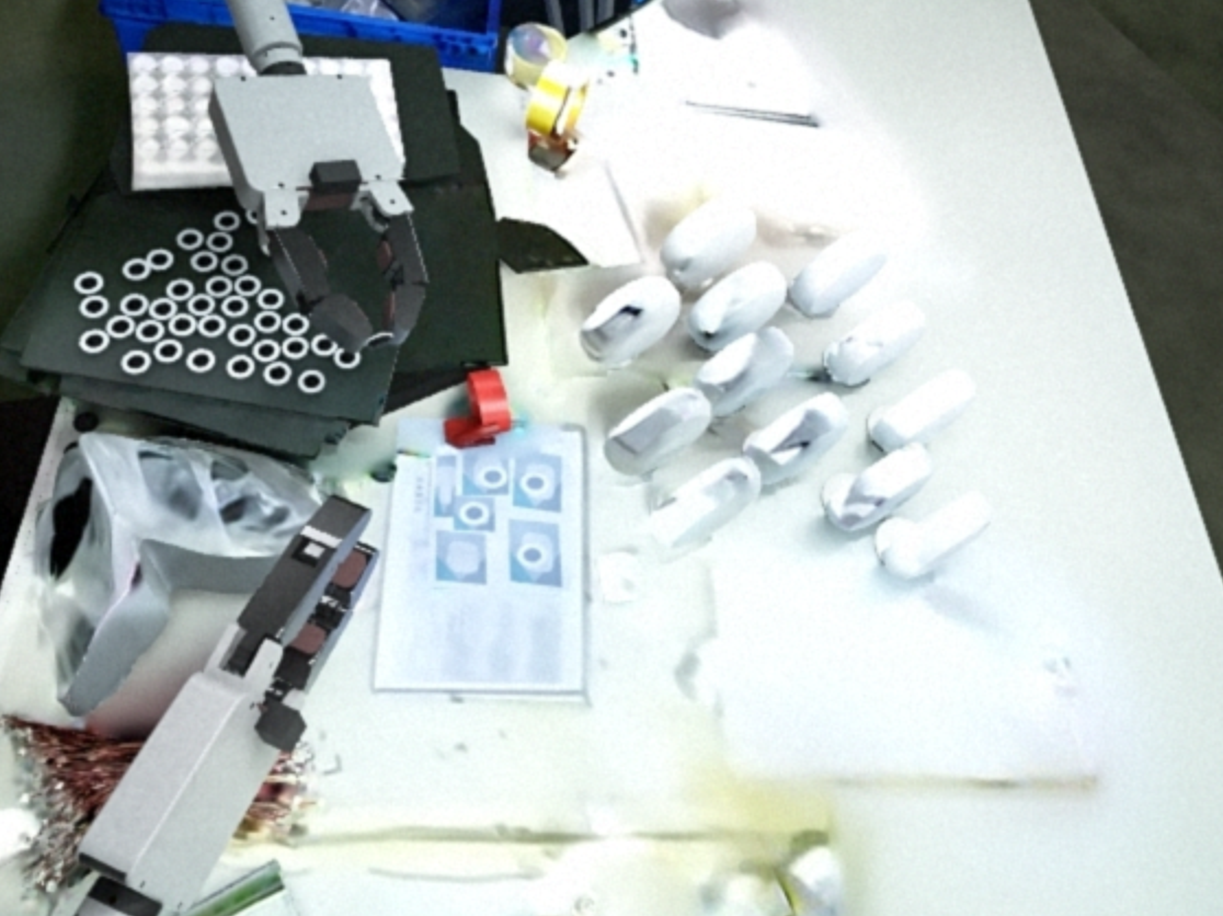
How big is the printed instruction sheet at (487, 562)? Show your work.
Actual size ≈ 27.7 cm
Endpoints: (481, 698), (493, 445)
Apparent size = √((493 − 481)² + (698 − 445)²) = 253 px
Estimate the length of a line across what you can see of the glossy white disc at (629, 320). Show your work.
Actual size ≈ 13.0 cm
Endpoints: (587, 359), (670, 284)
Apparent size = √((670 − 587)² + (359 − 284)²) = 112 px
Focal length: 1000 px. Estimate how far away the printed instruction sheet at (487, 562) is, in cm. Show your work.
Depth = focal length × actual size ÷ apparent size = 1000 × 27.7 ÷ 253 = 109.5 cm
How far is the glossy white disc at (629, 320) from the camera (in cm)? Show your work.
Depth = focal length × actual size ÷ apparent size = 1000 × 13.0 ÷ 112 = 116.1 cm
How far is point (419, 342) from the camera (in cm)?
113.9
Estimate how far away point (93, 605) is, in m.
0.940
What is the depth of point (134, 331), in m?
1.051
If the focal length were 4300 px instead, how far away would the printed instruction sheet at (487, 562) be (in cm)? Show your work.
Depth = focal length × actual size ÷ apparent size = 4300 × 27.7 ÷ 253 = 470.8 cm
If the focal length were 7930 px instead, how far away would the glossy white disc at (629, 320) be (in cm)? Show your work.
Depth = focal length × actual size ÷ apparent size = 7930 × 13.0 ÷ 112 = 920.4 cm
